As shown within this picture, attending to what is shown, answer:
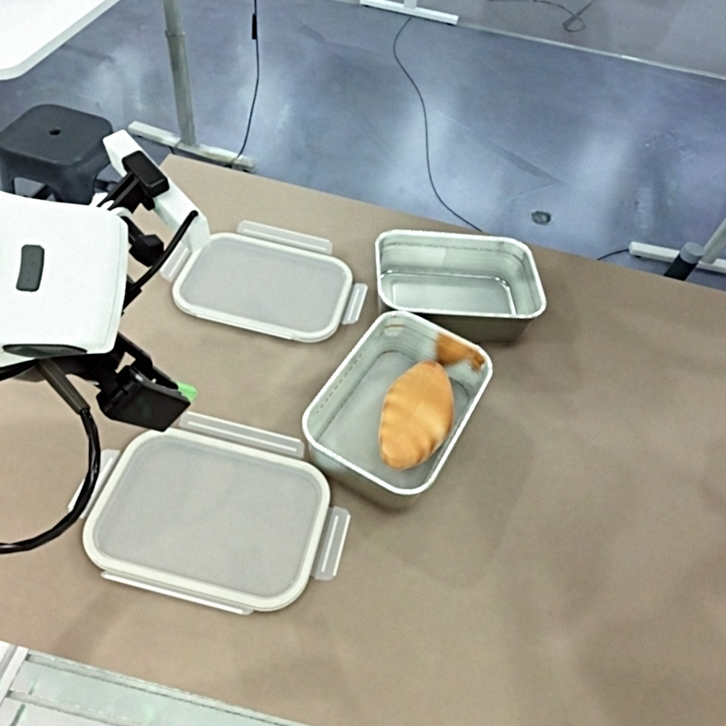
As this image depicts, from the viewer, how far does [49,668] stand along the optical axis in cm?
54.0

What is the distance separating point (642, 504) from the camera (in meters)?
0.570

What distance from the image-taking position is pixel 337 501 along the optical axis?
53.7 centimetres

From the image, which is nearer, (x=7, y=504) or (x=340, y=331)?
(x=7, y=504)

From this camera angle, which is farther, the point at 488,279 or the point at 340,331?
the point at 488,279

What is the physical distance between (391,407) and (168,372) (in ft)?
0.772

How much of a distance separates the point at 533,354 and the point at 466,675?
350mm

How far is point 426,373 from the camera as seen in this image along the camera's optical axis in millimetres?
589

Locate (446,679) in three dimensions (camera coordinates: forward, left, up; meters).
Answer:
(0.459, -0.065, -0.246)

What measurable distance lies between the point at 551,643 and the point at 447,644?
0.088 m

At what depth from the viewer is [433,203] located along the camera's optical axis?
2264mm

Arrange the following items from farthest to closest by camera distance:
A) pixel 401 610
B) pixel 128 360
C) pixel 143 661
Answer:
pixel 128 360
pixel 401 610
pixel 143 661

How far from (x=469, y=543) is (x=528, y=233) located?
1.893 metres

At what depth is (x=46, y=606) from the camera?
0.459 meters

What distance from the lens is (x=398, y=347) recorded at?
2.105 ft

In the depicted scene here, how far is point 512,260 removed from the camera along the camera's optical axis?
0.714 metres

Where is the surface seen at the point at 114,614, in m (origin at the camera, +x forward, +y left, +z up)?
(0.461, 0.194, -0.196)
